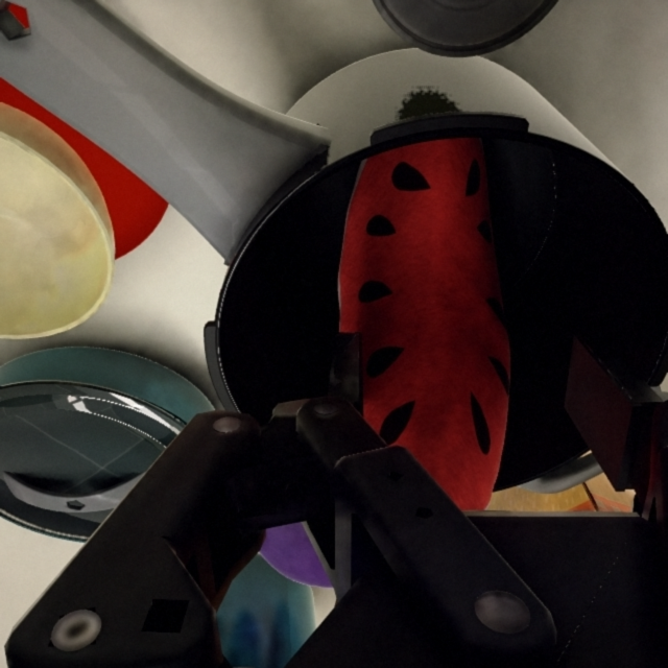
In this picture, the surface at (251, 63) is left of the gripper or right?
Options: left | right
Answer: left
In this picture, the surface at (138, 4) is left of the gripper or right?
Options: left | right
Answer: left
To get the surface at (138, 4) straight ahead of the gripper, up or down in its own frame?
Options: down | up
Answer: up
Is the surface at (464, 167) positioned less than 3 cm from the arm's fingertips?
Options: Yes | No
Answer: No
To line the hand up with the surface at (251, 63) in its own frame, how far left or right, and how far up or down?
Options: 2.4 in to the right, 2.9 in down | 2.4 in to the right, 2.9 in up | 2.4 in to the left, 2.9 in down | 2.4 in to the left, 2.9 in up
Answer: 2.4 in to the left, 2.9 in up
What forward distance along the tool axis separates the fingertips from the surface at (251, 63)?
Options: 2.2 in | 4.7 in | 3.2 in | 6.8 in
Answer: 2.2 in
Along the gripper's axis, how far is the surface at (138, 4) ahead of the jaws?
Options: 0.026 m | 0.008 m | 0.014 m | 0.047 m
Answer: 0.047 m
